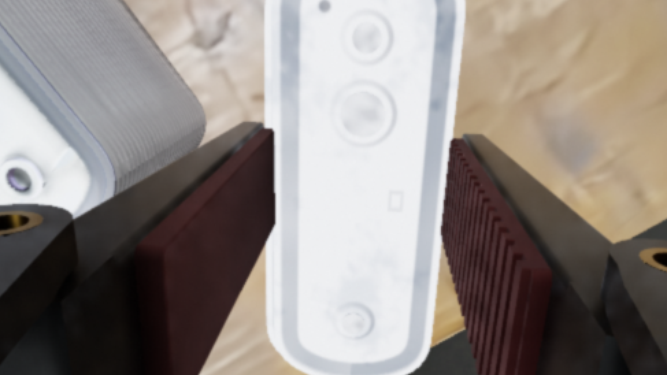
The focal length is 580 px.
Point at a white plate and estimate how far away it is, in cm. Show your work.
Position in the image: (392, 219)
Endpoints: (275, 159), (447, 159)
Apparent size = 447 - 275 = 172 px
Physical size ≈ 3.6 cm
Distance = focal length · physical size / apparent size = 580 · 3.6 / 172 = 12.1 cm
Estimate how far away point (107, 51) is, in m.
0.139
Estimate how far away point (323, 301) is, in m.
0.137
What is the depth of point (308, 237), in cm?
13.1
